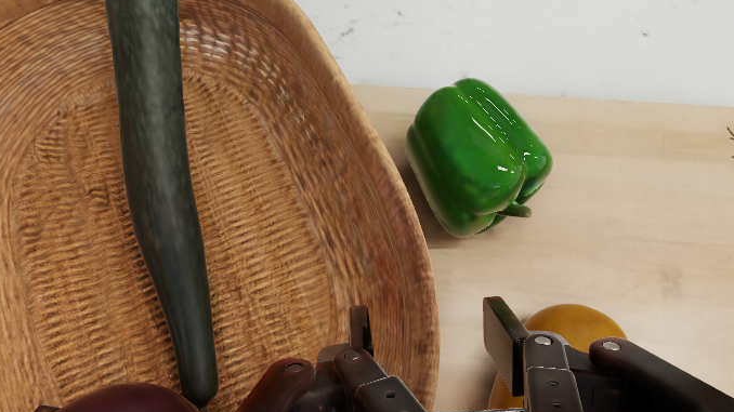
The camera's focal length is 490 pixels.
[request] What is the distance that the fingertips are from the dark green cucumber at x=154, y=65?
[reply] About 198 mm
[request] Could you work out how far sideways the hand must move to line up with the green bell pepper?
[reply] Right 45 mm
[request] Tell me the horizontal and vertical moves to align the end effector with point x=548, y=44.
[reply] Right 135 mm; up 137 mm
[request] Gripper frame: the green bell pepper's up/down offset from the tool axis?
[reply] Up 53 mm
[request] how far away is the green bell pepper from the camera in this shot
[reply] About 262 mm
